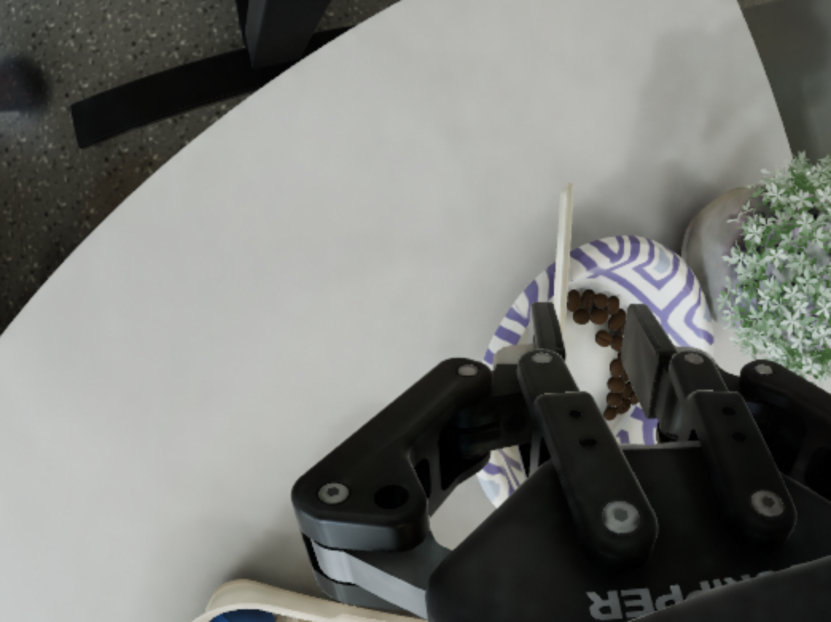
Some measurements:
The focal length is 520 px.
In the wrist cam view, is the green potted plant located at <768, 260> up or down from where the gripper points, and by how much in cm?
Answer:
Up by 1.1 cm
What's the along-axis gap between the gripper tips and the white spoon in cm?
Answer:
2.6 cm
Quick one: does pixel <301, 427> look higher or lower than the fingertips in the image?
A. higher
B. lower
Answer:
B
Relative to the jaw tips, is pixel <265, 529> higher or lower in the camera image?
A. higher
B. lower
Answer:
B
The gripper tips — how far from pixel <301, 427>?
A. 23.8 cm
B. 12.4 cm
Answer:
B
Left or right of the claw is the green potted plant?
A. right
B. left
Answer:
A
